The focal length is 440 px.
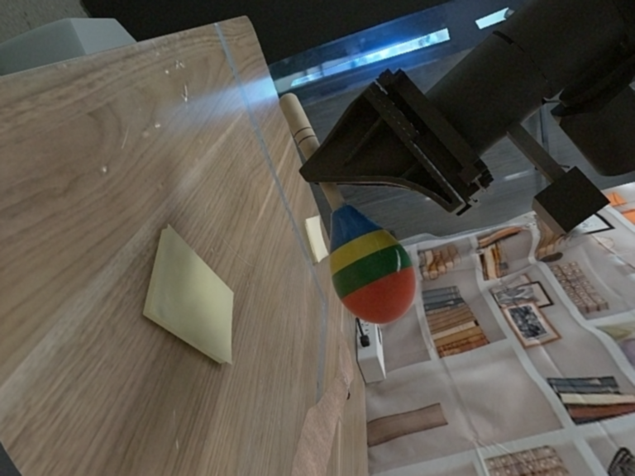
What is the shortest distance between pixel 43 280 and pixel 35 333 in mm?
26

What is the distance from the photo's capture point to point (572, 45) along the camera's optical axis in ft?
0.822

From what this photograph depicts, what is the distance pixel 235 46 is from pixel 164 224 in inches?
15.51

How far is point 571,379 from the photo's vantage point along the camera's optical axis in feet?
2.615

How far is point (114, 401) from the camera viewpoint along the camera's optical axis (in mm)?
238

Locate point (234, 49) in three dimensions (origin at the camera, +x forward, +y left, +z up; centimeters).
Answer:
(61.9, 11.6, 26.2)

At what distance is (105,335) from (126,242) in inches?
2.50

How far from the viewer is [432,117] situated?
0.883 ft

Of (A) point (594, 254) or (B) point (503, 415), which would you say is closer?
(B) point (503, 415)

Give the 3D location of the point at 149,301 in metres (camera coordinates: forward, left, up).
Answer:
(0.283, 0.107, -0.040)

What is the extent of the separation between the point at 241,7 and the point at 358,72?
53.5 cm

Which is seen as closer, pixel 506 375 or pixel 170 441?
pixel 170 441

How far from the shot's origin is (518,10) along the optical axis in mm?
267

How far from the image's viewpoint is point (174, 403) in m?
0.288

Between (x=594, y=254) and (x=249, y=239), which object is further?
(x=594, y=254)

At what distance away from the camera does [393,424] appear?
2.742 feet

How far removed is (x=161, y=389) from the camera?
0.915 feet
